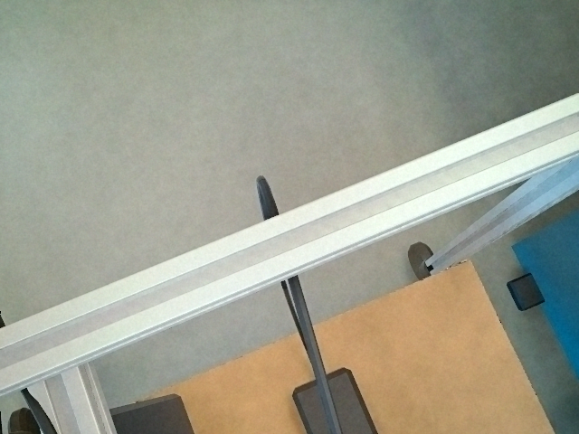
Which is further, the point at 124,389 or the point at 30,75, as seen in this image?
the point at 30,75

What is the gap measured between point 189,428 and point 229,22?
1.854 feet

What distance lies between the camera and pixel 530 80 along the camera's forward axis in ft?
2.893

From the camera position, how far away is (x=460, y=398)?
0.622 metres

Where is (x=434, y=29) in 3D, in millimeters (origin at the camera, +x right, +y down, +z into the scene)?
(205, -265, 901)

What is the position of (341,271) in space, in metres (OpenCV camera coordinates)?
(0.067, 0.071, 0.824)

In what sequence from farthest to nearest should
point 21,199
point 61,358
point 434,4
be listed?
point 434,4, point 21,199, point 61,358

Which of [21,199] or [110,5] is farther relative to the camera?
[110,5]

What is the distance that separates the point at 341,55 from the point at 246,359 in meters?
0.464

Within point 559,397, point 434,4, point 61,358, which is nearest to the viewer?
point 61,358

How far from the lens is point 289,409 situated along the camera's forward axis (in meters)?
0.621

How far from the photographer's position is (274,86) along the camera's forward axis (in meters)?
0.883

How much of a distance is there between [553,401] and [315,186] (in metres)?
0.400

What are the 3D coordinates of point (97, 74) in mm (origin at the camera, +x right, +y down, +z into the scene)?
(-268, -198, 889)

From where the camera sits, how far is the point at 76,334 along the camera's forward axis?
0.222 metres

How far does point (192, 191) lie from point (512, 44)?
0.490 m

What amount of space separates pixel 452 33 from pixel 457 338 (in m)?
0.467

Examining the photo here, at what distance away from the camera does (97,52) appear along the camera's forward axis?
0.896 metres

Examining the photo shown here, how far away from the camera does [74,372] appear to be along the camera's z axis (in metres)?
0.233

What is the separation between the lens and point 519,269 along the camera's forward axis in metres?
0.823

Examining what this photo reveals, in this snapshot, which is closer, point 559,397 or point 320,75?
point 559,397

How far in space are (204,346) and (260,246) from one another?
0.603 metres

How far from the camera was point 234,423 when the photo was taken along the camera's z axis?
61.8 cm
